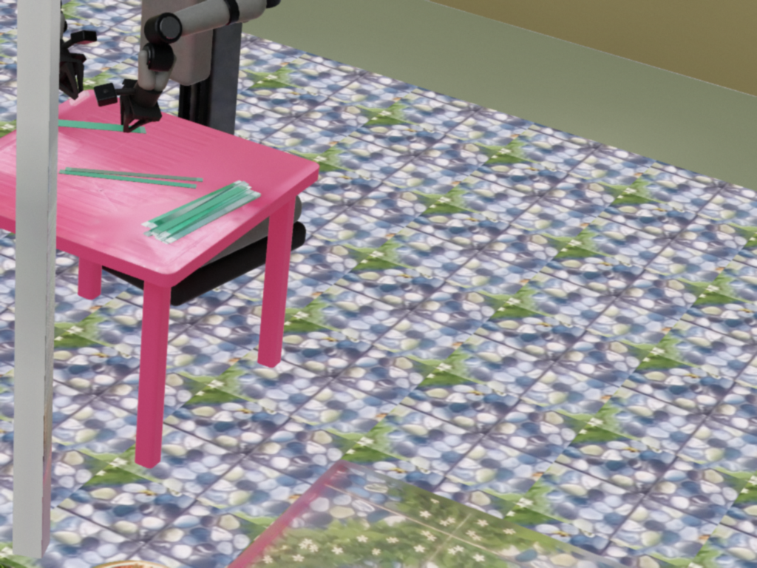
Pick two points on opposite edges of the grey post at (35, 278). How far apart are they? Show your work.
Actual size ≈ 8.0 cm
Opposite edges: (14, 278), (55, 279)
Apparent size = √((55 - 14)² + (279 - 278)²) = 41 px
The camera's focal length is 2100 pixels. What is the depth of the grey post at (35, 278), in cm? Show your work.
Depth = focal length · actual size / apparent size = 2100 · 8.0 / 41 = 409.8 cm
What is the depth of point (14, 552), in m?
4.178
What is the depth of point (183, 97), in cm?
513.8
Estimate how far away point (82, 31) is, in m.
4.518
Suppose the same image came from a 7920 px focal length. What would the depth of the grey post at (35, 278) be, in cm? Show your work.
Depth = focal length · actual size / apparent size = 7920 · 8.0 / 41 = 1545.4 cm
